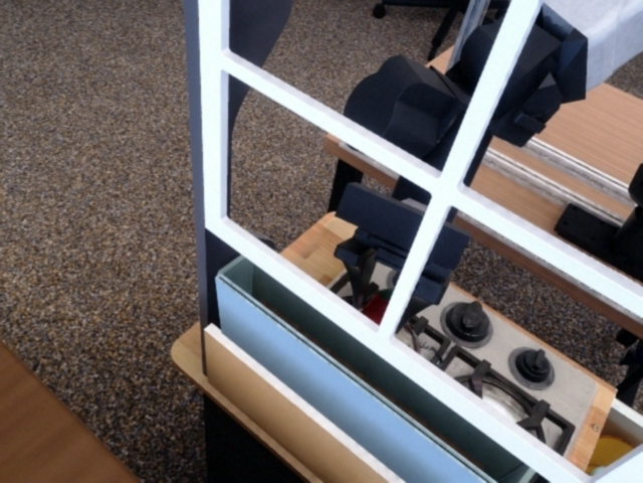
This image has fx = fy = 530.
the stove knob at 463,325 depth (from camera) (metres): 0.57
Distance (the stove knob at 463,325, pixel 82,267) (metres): 0.96
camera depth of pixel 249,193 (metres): 1.46
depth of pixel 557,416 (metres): 0.52
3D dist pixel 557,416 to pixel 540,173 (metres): 0.42
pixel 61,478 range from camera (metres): 0.31
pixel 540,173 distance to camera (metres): 0.82
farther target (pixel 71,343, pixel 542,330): pixel 542,330
